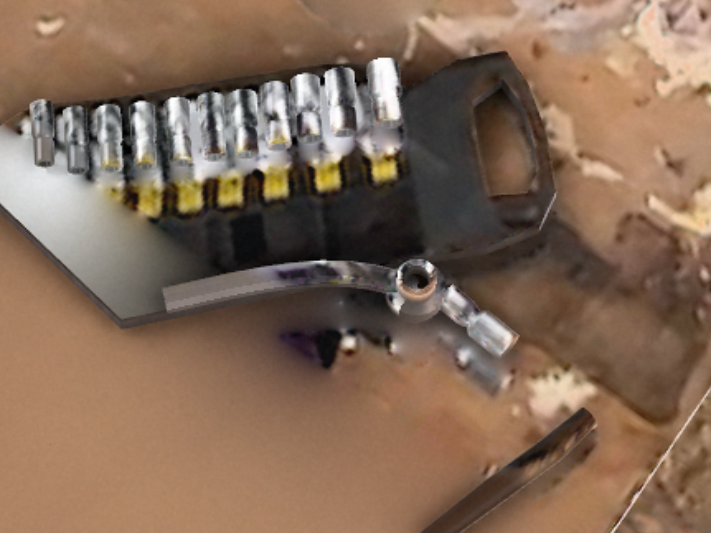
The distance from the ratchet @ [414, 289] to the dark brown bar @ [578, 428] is 0.11 m.
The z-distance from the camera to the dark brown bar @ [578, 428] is 1.50 m.
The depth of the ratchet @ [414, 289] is 1.51 m.
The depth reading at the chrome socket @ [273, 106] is 1.54 m.
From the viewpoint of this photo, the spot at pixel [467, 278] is 1.54 m away.
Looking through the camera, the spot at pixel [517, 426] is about 1.51 m away.
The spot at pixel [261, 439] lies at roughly 1.50 m from the camera.
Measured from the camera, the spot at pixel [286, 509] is 1.49 m away.
